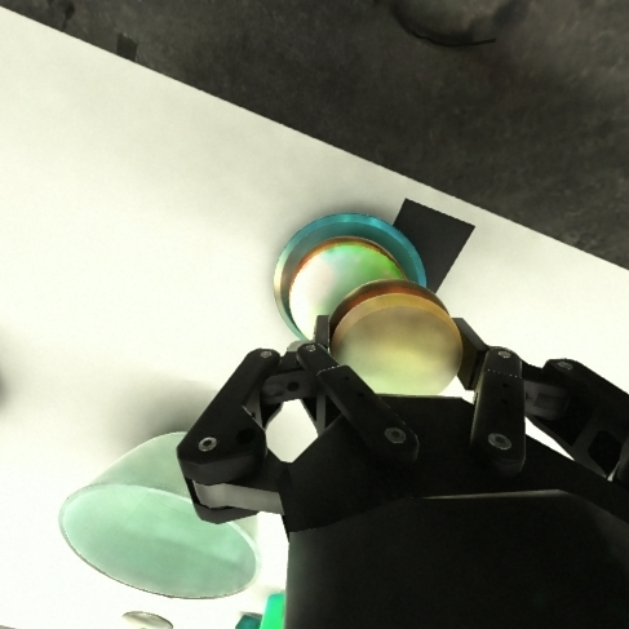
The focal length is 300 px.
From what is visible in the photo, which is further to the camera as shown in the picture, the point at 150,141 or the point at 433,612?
the point at 150,141

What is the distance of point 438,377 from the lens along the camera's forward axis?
0.460 ft

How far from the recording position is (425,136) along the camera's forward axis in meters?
0.86

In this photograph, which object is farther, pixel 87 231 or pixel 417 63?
pixel 417 63

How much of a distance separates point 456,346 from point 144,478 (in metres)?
0.22

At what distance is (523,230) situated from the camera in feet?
0.62

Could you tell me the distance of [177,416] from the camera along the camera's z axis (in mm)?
269

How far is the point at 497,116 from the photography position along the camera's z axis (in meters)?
0.83

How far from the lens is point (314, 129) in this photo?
86.9cm

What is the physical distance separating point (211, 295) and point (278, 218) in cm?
7.3

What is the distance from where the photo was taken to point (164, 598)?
43.1cm

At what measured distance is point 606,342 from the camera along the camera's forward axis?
21.3 centimetres

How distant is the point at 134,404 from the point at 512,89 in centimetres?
105.7

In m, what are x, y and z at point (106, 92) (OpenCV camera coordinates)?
(-0.113, -0.118, 0.175)

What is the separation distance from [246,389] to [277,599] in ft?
1.59

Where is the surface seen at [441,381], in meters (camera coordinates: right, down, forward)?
(0.060, 0.033, 0.141)

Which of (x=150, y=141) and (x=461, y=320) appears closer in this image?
(x=461, y=320)
